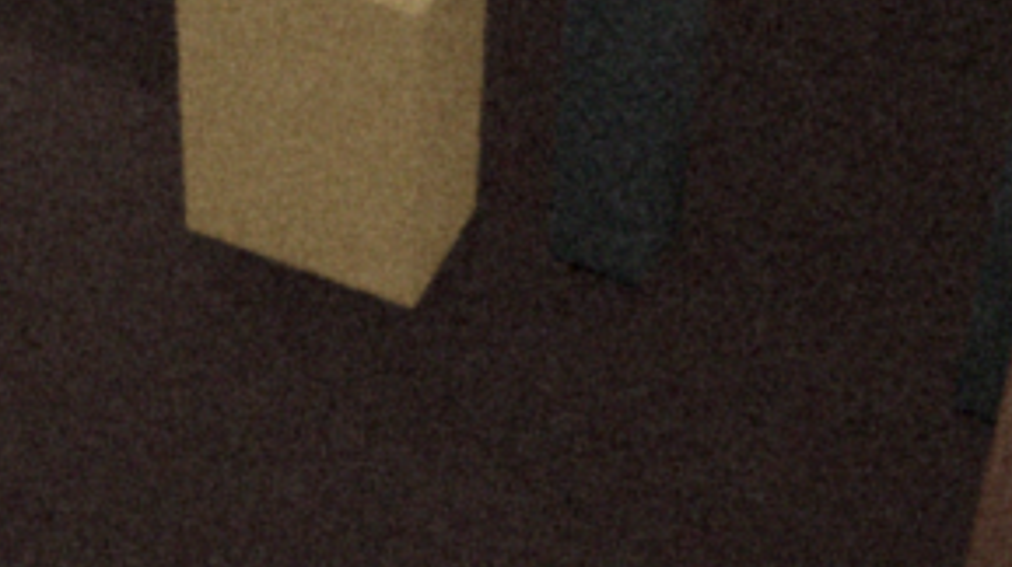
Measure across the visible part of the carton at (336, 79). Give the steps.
Actual size ≈ 33.4 cm
Edge pixels: (178, 72), (483, 87)
Apparent size = √((483 − 178)² + (87 − 72)²) = 305 px
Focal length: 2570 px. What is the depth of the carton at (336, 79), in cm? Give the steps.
Depth = focal length × actual size ÷ apparent size = 2570 × 33.4 ÷ 305 = 281.4 cm
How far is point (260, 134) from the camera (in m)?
2.794
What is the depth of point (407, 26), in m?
2.589
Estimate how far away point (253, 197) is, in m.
2.858
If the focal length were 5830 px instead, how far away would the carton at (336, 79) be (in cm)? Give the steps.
Depth = focal length × actual size ÷ apparent size = 5830 × 33.4 ÷ 305 = 638.4 cm
